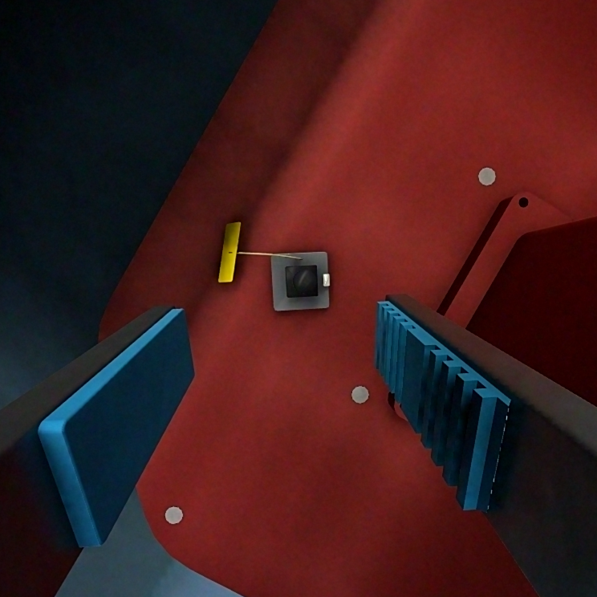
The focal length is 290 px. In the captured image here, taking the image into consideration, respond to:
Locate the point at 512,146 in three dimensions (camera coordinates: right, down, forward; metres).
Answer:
(0.150, -0.106, 0.203)

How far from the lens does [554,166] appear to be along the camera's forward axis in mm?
205

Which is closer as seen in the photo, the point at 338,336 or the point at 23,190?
the point at 338,336

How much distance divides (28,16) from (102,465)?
31.49 inches

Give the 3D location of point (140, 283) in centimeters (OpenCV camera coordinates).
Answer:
(-10.7, -1.0, 19.4)

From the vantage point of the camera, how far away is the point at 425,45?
0.198m

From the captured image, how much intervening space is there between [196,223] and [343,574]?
0.888ft

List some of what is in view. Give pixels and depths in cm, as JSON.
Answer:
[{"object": "circuit board", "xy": [297, 275], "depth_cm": 16.7}]

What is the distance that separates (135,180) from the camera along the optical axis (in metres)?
0.503

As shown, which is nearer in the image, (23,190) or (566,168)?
(566,168)

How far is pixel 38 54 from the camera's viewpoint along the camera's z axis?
1.609ft

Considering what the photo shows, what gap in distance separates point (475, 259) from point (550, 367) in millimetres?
88

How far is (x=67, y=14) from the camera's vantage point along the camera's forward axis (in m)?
0.491

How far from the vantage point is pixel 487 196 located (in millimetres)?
203

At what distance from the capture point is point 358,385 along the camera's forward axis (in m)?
0.203

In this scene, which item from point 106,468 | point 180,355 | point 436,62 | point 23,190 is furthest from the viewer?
point 23,190

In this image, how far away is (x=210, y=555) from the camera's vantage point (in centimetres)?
20.1

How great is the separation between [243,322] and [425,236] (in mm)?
141
